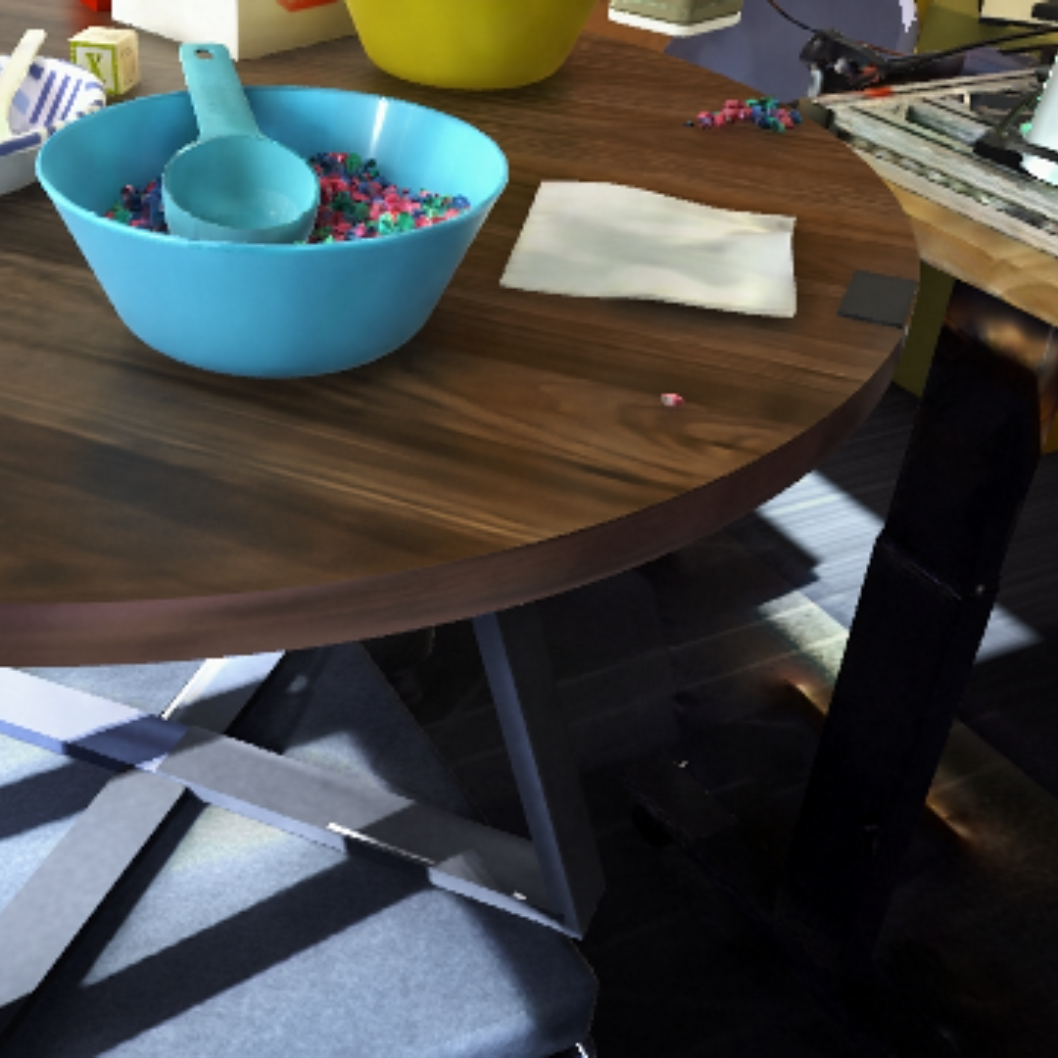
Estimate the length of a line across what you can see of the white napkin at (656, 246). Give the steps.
True size ≈ 12.1 cm
Edge pixels: (520, 232), (793, 260)
Size in the image = √((793 - 520)² + (260 - 232)²) = 274 px
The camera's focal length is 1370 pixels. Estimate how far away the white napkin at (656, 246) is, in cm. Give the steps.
Distance from the camera = focal length × true size / size in the image = 1370 × 12.1 / 274 = 60.5 cm
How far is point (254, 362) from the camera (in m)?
0.49
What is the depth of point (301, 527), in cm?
42.8
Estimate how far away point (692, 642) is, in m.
2.07
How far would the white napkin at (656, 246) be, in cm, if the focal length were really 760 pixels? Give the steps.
Distance from the camera = focal length × true size / size in the image = 760 × 12.1 / 274 = 33.6 cm
